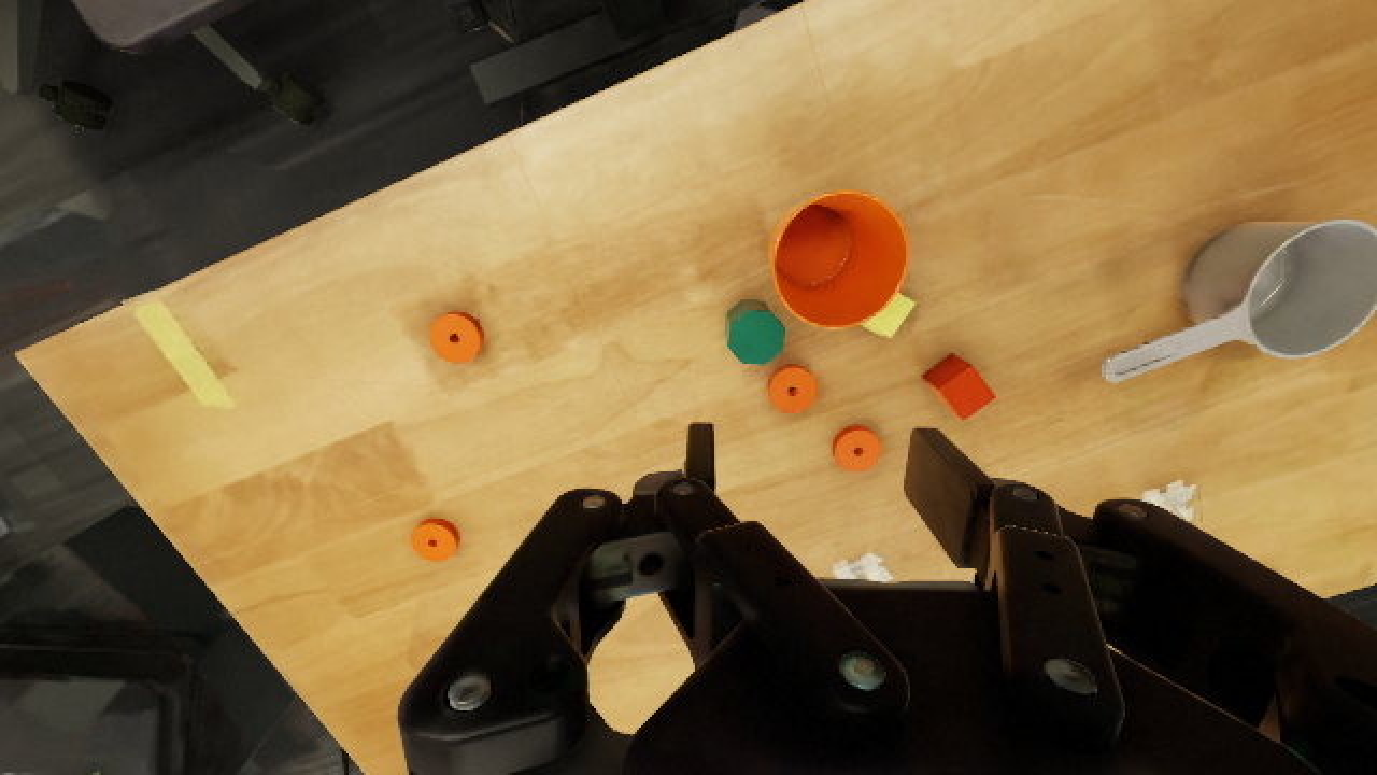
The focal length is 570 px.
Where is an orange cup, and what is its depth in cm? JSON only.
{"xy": [853, 261], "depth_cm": 38.9}
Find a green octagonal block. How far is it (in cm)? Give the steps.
Position in the image: (760, 345)
Edges: (733, 308), (772, 356)
Span in pixels = √((772 − 733)² + (356 − 308)²) = 62 px
Actual span ≈ 4.4 cm
Depth = focal length × actual span ÷ span in pixels = 570 × 4.4 ÷ 62 = 40.5 cm
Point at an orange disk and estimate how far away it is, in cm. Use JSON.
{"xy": [844, 442], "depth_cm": 44.1}
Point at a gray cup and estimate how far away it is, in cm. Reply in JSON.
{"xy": [1319, 283], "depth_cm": 38.7}
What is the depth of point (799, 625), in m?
0.078
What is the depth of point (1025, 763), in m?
0.066
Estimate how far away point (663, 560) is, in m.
0.119
